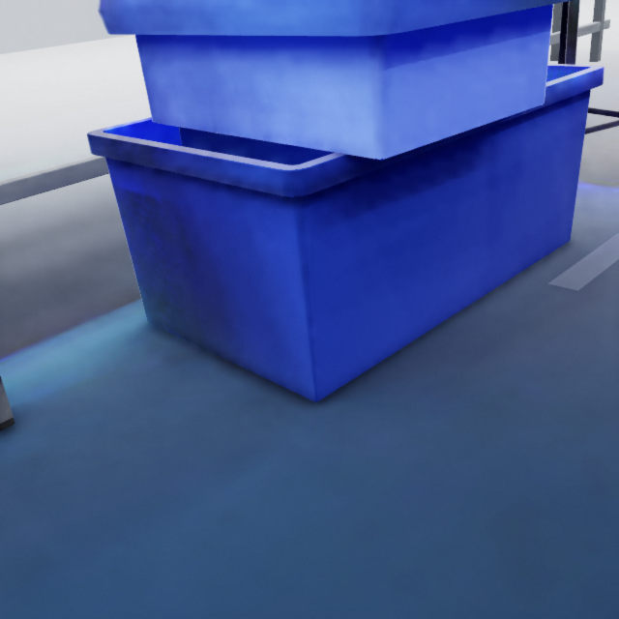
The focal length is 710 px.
Prompt: Which sits in front relative to the camera, the surface at [477, 605] or the blue crate at [341, 304]?
Response: The surface at [477, 605].

Prompt: In three-dimensional space, how far apart are the blue crate at [341, 304] and the surface at [260, 340]?
Response: Around 5.3 in.

Prompt: How far is it from the surface at [477, 605] over to the surface at [611, 392]?
Response: Around 15.9 in.

Prompt: which of the surface at [300, 283] and the surface at [30, 351] does the camera see from farther away
Response: The surface at [30, 351].

